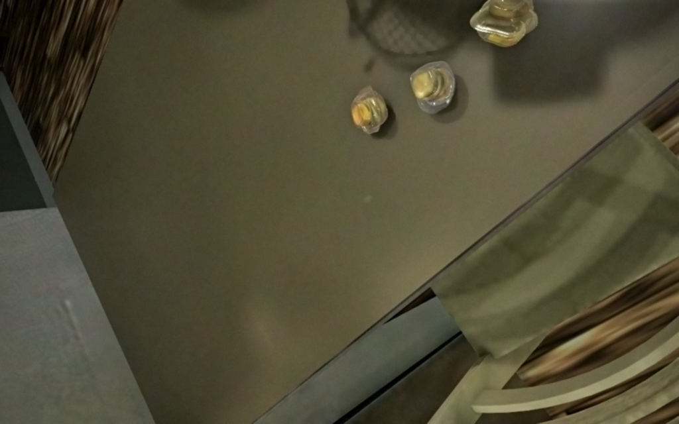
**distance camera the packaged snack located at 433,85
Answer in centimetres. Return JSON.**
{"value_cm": 39.5}

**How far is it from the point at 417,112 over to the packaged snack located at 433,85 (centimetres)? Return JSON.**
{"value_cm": 5.4}

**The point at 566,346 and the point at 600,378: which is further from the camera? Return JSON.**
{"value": "point at 566,346"}

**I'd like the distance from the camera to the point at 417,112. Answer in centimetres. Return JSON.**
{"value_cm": 44.8}

